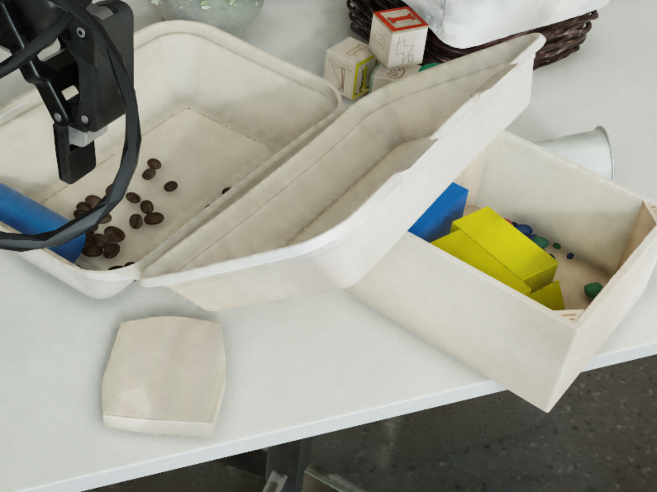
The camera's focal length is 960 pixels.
between the toy block seen at 390,45 and the yellow block seen at 499,243 which is further from camera
Answer:
The toy block
between the surface at 45,128 and the surface at 351,227 which is further from camera
Answer:
The surface at 45,128
between the takeout clamshell box seen at 370,185 and the surface at 232,11 which is further from camera
Answer:
The surface at 232,11
between the surface at 79,106 and the surface at 599,470 which is further from camera
Answer:
The surface at 599,470
between the surface at 561,72 and the surface at 556,347 which is further from camera
Answer:
The surface at 561,72
